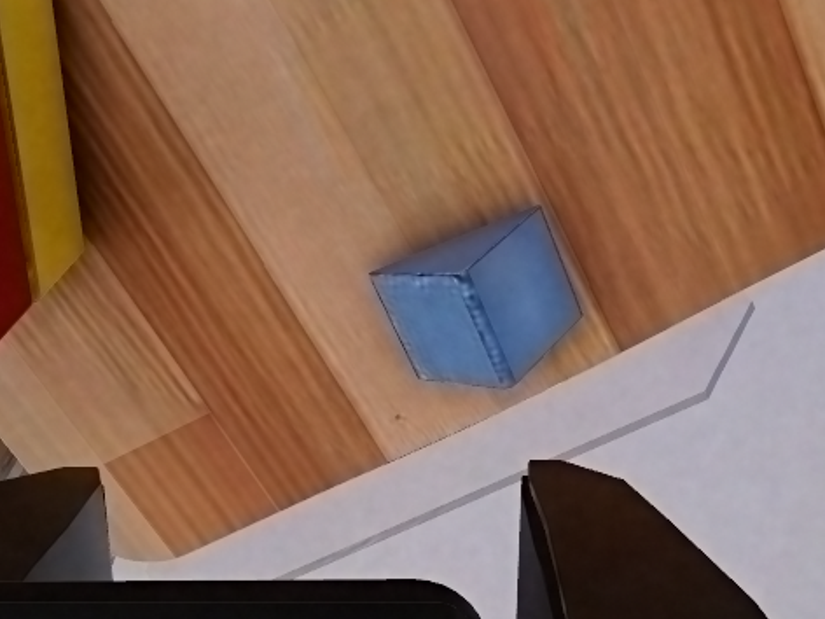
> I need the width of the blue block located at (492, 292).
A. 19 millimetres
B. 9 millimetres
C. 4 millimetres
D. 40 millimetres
D.
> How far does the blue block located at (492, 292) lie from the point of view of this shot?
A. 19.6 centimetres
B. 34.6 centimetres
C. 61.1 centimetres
A.
